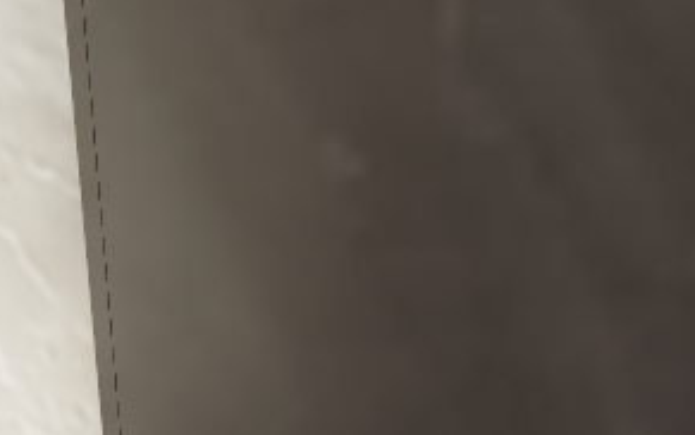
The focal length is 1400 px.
Operator: Find the distance between the surface at [149, 84] and the camera. I need it in mm. Use a full sentence.
Robot: From the lens, the surface at [149, 84] is about 112 millimeters away.
Operator: Range to the surface at [607, 414] (mm)? Use a full sentence.
Robot: The surface at [607, 414] is at a depth of 114 millimeters.
Operator: What depth does the camera see the surface at [158, 256] at (mm)? Use a full sentence.
Robot: The surface at [158, 256] lies at roughly 115 millimeters from the camera.
Operator: Depth estimate for the surface at [357, 364], please. I need it in mm. Use a full sentence.
Robot: From the lens, the surface at [357, 364] is about 116 millimeters away.
Operator: is the surface at [517, 75] further away than 81 millimeters from cam
Answer yes or no.
Robot: yes
